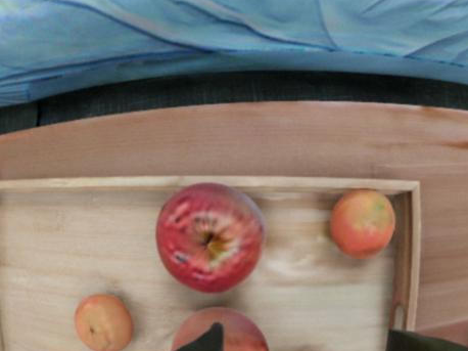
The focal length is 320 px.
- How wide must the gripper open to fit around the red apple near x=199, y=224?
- 7.2 cm
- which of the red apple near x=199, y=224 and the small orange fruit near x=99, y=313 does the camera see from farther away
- It's the small orange fruit.
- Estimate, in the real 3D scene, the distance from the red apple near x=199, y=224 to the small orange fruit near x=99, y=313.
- It comes to 11.6 cm.
